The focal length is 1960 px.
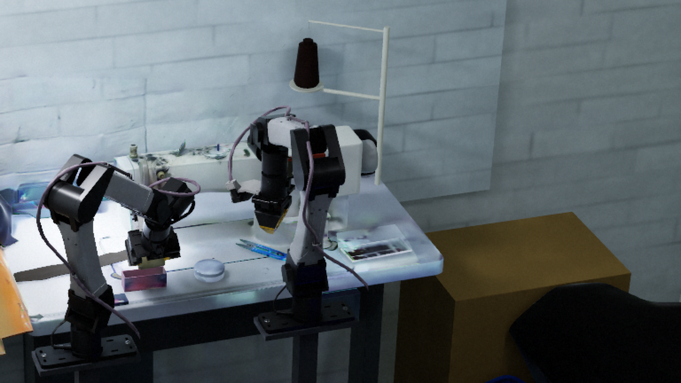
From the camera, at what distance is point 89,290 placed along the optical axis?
12.901 feet

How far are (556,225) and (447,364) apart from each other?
50.1 centimetres

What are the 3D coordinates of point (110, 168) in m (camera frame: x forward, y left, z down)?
(3.832, 0.449, -0.044)

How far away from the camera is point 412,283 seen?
4832 mm

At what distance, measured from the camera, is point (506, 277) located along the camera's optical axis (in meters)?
4.692

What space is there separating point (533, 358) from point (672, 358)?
0.362 meters

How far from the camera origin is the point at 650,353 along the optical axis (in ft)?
14.623

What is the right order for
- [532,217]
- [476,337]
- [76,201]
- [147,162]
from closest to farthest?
[76,201] < [147,162] < [476,337] < [532,217]

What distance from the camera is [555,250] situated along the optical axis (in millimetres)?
4821

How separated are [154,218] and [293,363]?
476 mm

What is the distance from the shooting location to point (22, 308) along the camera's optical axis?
4.157 metres

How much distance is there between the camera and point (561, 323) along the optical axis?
15.095ft

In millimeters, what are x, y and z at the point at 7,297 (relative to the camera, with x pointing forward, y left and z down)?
(4197, 711, 226)

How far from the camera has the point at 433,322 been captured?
4.737 m

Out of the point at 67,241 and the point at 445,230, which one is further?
the point at 445,230

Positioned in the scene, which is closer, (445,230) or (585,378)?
(585,378)

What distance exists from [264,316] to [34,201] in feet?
2.442
